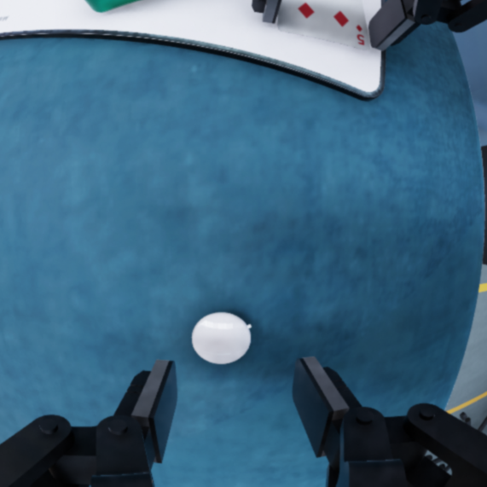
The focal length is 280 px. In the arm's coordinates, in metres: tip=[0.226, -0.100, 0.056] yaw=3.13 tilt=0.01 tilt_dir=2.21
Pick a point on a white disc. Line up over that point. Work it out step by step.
White disc: at (217, 335)
Going straight down, the gripper lands at: (232, 347)
Gap right in the picture ≈ -0.007 m
Gap up in the picture ≈ 0.008 m
Picture right, in the arm's axes = (cos(yaw), sin(yaw)) = (cos(3.13), sin(3.13)) = (-1.000, 0.012)
Picture up, in the arm's axes = (-sin(yaw), cos(yaw)) = (-0.012, -1.000)
Move = gap right · picture right + gap up · picture up = -0.007 · (-1.000, 0.012) + 0.008 · (-0.012, -1.000) = (0.007, -0.008) m
Goal = tip + move = (0.226, -0.100) + (0.007, -0.008) = (0.233, -0.108) m
Length of the move = √(0.007² + (-0.008)²) = 0.011 m
Already lined up (within 0.02 m)? 0.011 < 0.02, so yes
